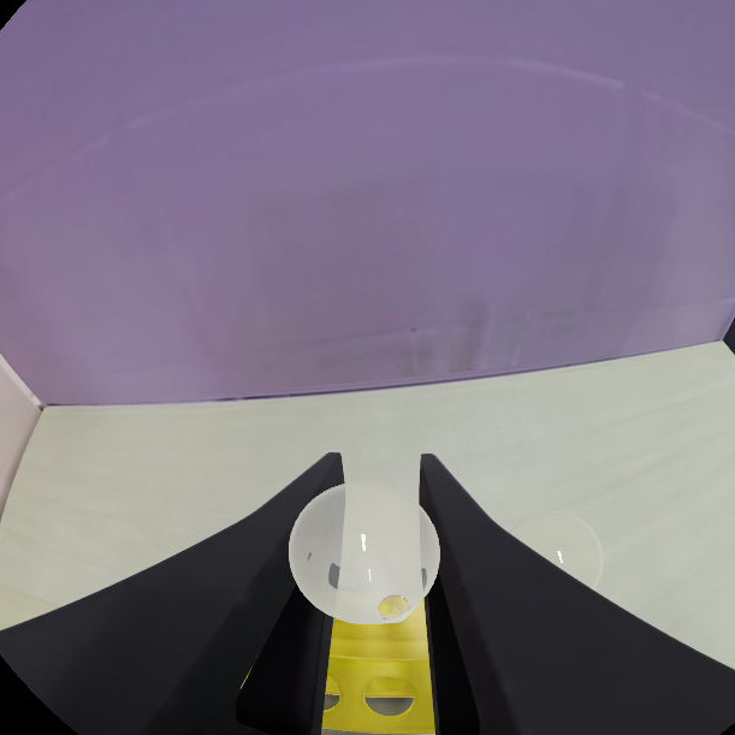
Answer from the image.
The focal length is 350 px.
<question>Does the clear empty test tube near (383, 541) lie farther from the camera than point (673, 573)? Answer yes or no.</question>
<answer>No.</answer>
<question>Compare the depth of point (609, 484) and point (427, 687). Which is farther?</question>
<answer>Point (609, 484).</answer>
<question>Determine the additional camera distance of point (169, 430) over point (689, 539).</question>
<answer>138 millimetres.</answer>
